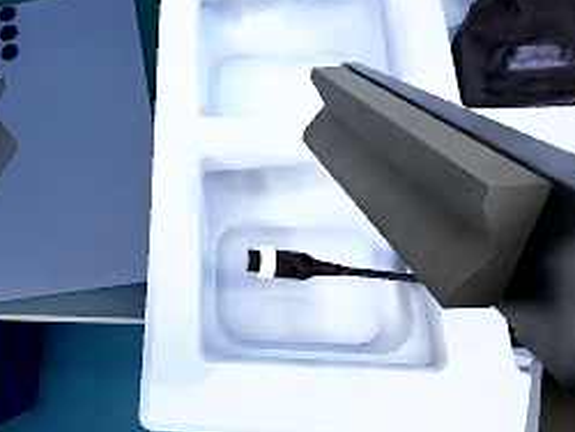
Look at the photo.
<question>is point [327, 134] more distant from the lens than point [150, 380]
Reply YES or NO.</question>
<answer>NO</answer>
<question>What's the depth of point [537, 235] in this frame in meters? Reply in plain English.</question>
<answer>The distance from the camera to point [537, 235] is 0.063 m.</answer>
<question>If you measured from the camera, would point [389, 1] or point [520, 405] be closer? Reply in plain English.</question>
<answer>Looking at point [389, 1] and point [520, 405], what sits nearer the lens is point [520, 405].</answer>
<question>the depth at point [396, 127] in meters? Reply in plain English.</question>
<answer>From where the picture was taken, point [396, 127] is about 0.075 m away.</answer>
